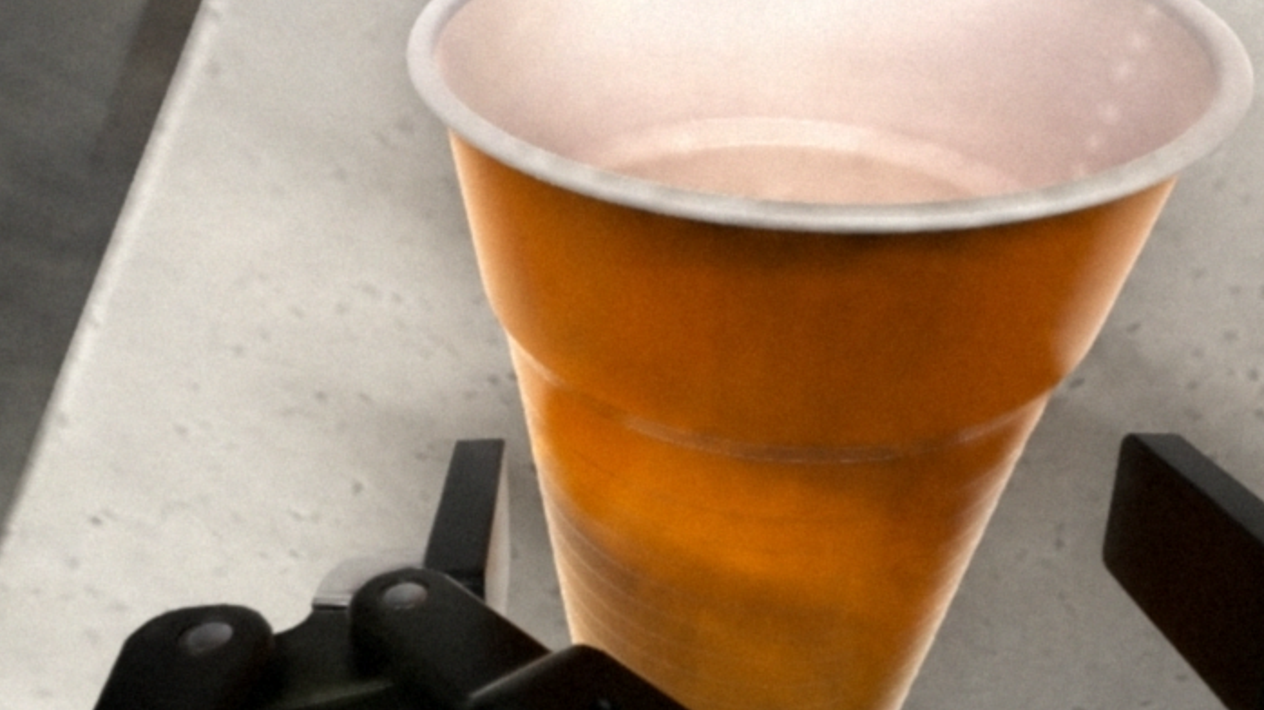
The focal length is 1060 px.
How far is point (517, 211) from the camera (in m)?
0.109
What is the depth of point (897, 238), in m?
0.092
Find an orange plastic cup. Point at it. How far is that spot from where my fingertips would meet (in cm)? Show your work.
Where the fingertips would meet: pixel (788, 456), depth ~ 16.4 cm
Orange plastic cup: pixel (708, 238), depth ~ 9.5 cm
Forward = object depth - fingertip depth = 9.5 - 16.4 = -6.9 cm
Right of the fingertips ~ -2.2 cm
Down from the fingertips ~ -2.6 cm
Distance = sqrt(forward**2 + right**2 + down**2) = sqrt((-6.9)**2 + (-2.2)**2 + (-2.6)**2) = 7.7 cm
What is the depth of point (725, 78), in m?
0.171
